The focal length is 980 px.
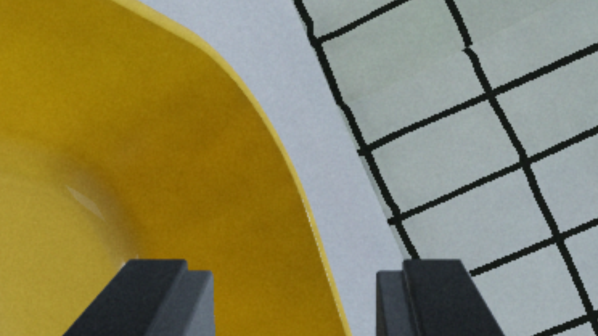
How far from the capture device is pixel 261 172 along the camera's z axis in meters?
0.307

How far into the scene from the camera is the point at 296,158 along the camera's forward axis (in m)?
0.511

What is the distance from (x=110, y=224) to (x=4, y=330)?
2.60 inches

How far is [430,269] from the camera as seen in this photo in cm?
10.4

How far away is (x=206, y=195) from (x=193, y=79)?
4.0cm

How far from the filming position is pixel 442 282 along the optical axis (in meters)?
0.099

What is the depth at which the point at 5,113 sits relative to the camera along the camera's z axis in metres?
0.263

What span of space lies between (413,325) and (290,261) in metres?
0.214

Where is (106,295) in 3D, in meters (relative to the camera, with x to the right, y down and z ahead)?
(-0.019, 0.013, 0.097)

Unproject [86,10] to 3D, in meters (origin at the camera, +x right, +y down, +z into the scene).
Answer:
(-0.052, -0.038, 0.240)

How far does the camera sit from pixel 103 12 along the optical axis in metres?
0.244

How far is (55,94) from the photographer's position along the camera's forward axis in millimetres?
266

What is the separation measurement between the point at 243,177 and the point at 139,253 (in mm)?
42

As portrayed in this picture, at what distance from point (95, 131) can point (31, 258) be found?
43mm

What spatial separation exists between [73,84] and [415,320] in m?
0.193

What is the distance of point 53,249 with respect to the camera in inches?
11.16

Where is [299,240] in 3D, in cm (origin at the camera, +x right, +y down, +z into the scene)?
(0.0, 2.3, 30.3)

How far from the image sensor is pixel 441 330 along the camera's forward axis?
0.086 meters
